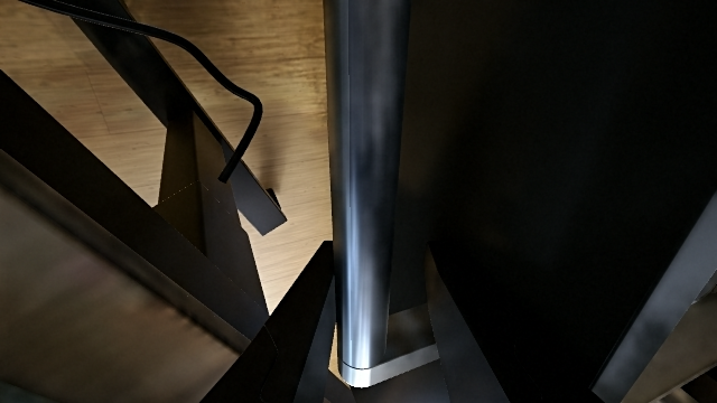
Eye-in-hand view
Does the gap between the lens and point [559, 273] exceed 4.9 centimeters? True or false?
True.
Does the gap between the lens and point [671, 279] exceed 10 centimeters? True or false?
False.
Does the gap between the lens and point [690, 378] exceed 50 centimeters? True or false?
False.
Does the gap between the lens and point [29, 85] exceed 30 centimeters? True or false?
True.
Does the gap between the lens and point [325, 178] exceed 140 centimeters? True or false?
False.
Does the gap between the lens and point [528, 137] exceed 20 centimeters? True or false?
False.
